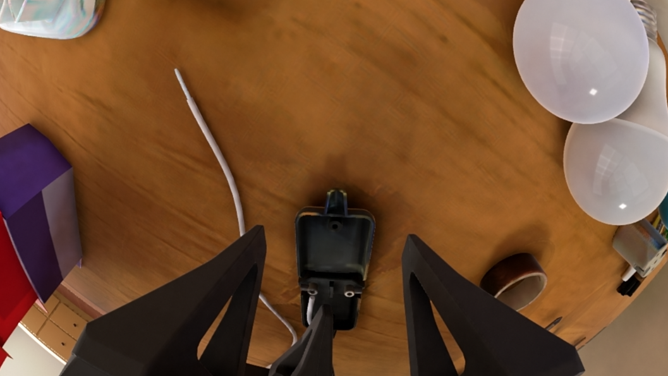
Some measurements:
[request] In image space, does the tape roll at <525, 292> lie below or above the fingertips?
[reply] below
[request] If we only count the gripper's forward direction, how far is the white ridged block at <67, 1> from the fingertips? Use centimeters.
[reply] 1.1
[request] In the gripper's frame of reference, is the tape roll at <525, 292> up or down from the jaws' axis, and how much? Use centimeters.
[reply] down 7.1
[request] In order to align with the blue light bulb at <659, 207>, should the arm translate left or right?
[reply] right
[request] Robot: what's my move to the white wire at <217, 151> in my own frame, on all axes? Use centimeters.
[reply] left 5.1, up 2.8 and forward 2.2
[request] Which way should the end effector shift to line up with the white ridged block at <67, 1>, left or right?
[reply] left
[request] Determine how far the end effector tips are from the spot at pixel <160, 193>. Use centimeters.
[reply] 9.6
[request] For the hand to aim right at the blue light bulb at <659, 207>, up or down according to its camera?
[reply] down
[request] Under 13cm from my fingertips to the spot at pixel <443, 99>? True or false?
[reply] true
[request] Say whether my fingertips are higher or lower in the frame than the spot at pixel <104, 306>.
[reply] higher
